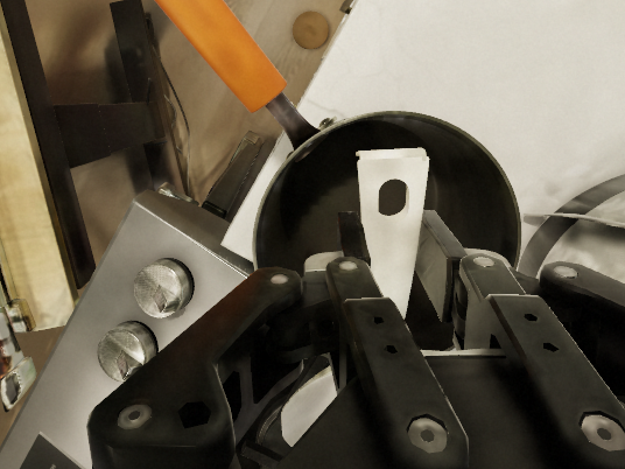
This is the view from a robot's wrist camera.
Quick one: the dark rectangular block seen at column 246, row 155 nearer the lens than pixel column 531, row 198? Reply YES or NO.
NO
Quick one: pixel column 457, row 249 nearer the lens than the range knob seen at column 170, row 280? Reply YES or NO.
YES
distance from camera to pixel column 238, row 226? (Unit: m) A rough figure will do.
0.41 m
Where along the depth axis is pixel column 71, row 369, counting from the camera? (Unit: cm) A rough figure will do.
47 cm
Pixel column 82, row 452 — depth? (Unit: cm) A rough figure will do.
48 cm
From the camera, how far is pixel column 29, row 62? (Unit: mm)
598 mm
